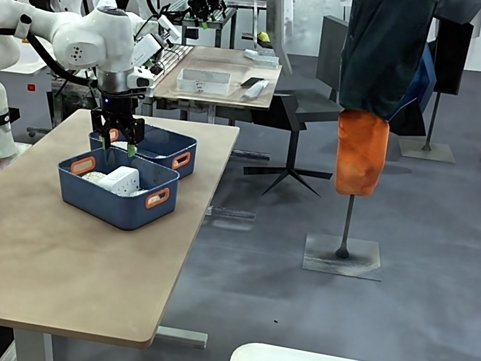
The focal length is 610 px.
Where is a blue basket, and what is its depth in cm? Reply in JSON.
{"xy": [155, 182], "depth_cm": 161.1}
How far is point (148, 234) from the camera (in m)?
1.452
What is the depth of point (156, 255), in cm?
137.3
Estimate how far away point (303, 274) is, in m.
2.968
